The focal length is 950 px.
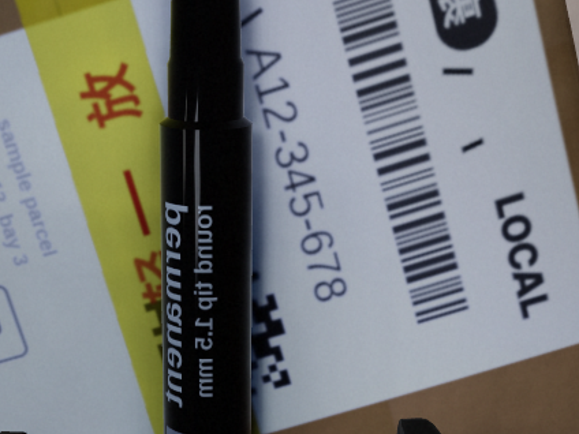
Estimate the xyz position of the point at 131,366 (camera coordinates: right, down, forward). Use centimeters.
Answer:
(-2.6, 2.5, 15.9)

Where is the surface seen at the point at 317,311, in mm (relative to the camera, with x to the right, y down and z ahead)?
(5, 16, 158)

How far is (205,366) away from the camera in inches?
5.73

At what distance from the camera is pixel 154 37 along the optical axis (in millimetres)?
146

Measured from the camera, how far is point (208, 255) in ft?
0.464

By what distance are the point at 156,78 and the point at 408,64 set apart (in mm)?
40

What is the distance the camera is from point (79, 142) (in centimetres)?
15.0

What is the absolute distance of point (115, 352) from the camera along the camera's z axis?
0.519 feet

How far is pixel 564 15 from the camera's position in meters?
0.151

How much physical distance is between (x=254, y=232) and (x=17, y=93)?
0.044 m

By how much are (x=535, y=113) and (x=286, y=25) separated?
4.3 centimetres

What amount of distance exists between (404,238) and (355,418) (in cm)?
3.2

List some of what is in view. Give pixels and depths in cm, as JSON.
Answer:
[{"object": "black marker pen", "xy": [194, 187], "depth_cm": 13.9}]

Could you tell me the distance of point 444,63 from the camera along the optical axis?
150mm

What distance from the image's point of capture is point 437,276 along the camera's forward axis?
0.158 m
